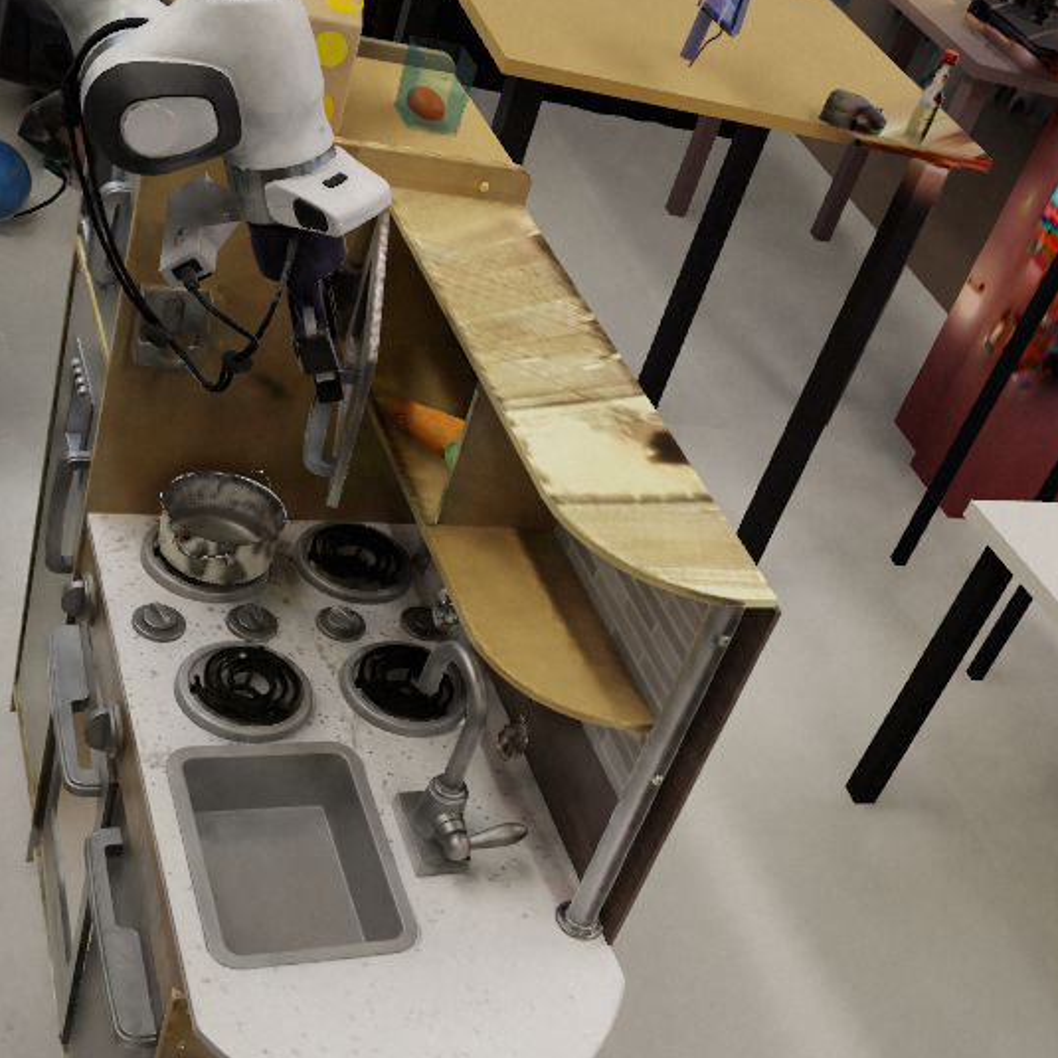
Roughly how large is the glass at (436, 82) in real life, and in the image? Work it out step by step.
Actual size ≈ 9.9 cm
Opposite edges: (424, 132), (446, 41)
Apparent size = sqrt((446 - 424)^2 + (132 - 41)^2) = 94 px
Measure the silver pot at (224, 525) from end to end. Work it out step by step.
Actual size ≈ 12.9 cm
Opposite edges: (160, 526), (284, 526)
Apparent size = 284 - 160 = 124 px
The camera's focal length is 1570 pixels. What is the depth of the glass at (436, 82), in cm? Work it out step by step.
Distance from the camera = focal length * actual size / apparent size = 1570 * 9.9 / 94 = 165.4 cm
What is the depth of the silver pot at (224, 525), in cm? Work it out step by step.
Distance from the camera = focal length * actual size / apparent size = 1570 * 12.9 / 124 = 163.3 cm
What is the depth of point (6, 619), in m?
2.33
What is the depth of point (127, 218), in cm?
152.0
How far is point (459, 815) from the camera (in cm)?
143.8
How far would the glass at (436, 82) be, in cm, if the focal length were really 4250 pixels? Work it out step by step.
Distance from the camera = focal length * actual size / apparent size = 4250 * 9.9 / 94 = 447.6 cm
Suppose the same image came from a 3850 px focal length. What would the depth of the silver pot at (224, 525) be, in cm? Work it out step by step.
Distance from the camera = focal length * actual size / apparent size = 3850 * 12.9 / 124 = 400.5 cm
